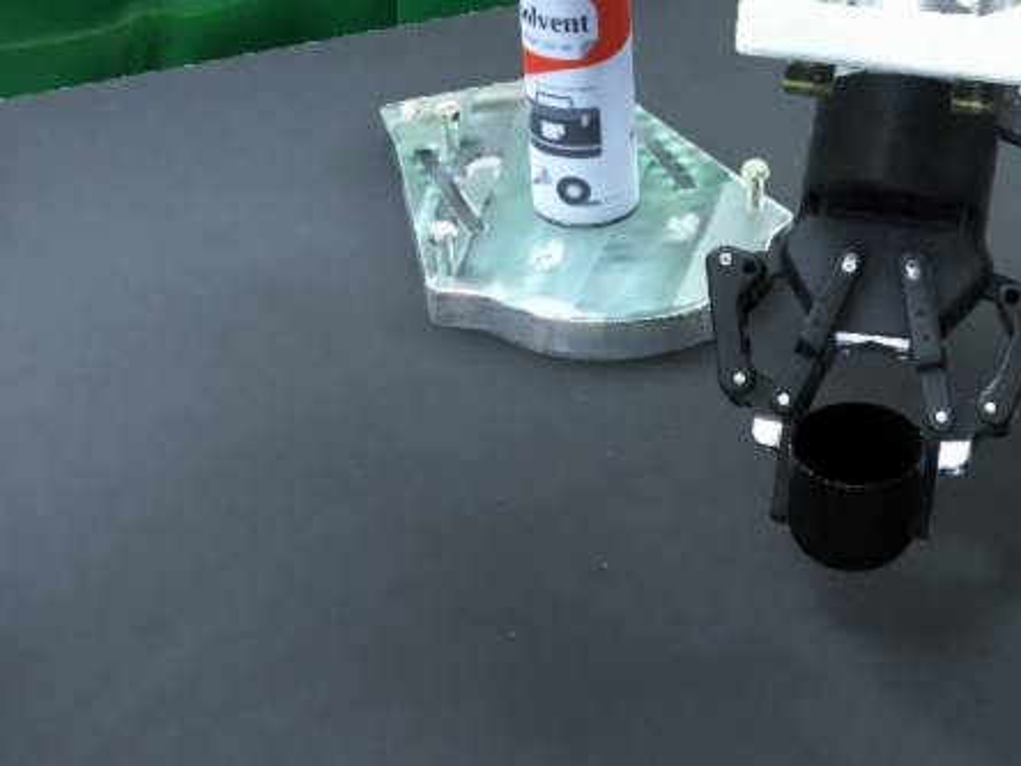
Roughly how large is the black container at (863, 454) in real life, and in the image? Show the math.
Actual size ≈ 6.7 cm
Edge pixels: (857, 403), (857, 572)
Apparent size = 572 - 403 = 169 px
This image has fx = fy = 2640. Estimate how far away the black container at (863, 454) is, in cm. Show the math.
Depth = focal length · actual size / apparent size = 2640 · 6.7 / 169 = 104.7 cm
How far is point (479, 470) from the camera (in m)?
1.152
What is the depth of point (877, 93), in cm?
101.2
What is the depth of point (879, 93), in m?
1.011
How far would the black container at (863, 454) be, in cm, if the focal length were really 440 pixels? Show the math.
Depth = focal length · actual size / apparent size = 440 · 6.7 / 169 = 17.4 cm
